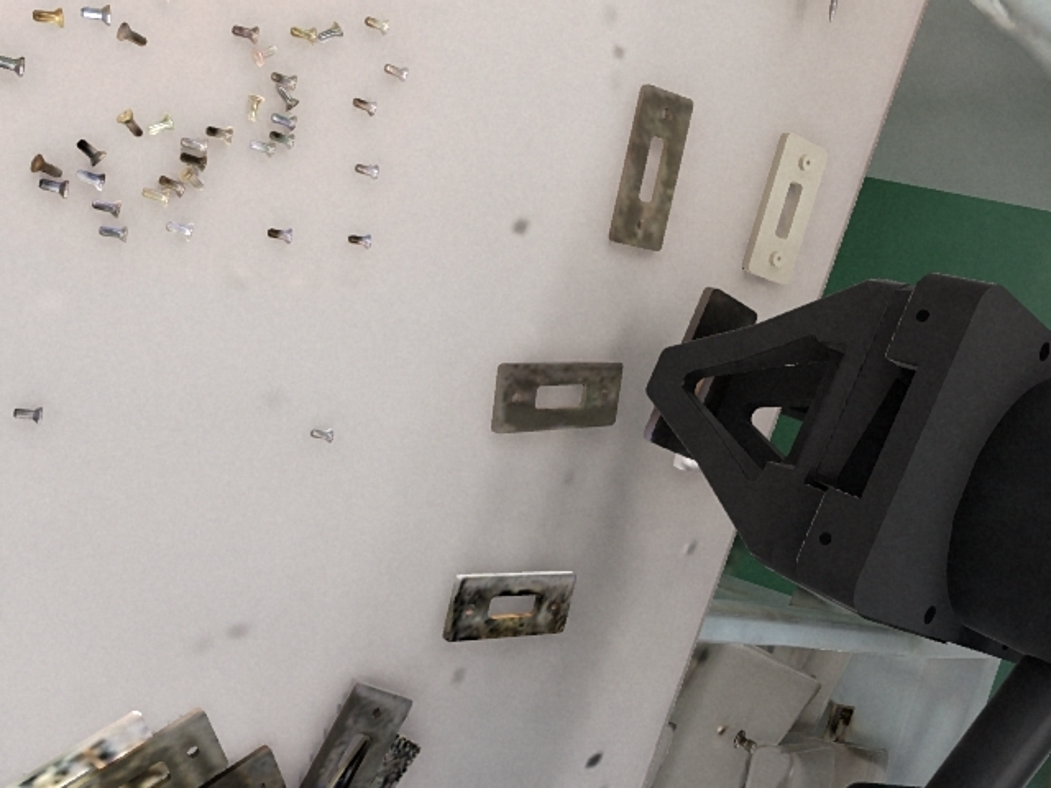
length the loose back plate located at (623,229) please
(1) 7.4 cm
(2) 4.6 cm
(2)
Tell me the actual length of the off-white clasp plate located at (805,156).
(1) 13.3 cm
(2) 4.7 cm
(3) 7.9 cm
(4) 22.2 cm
(2)
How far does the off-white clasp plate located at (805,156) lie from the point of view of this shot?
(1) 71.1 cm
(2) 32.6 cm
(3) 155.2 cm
(2)
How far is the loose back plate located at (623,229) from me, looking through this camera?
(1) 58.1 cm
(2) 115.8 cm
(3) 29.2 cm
(3)
